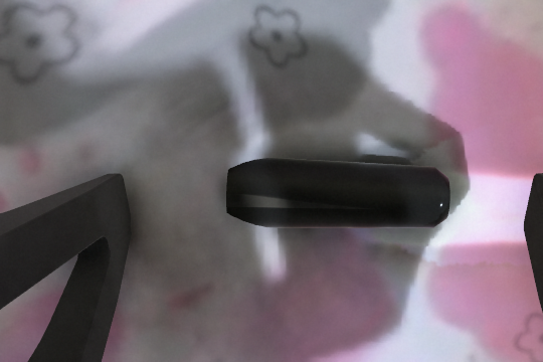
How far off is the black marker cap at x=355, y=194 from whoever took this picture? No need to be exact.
14 centimetres.

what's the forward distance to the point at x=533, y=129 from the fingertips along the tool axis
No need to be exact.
2 centimetres.

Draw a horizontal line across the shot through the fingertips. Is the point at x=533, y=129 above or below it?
Above.

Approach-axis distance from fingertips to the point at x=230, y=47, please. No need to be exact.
3 centimetres.

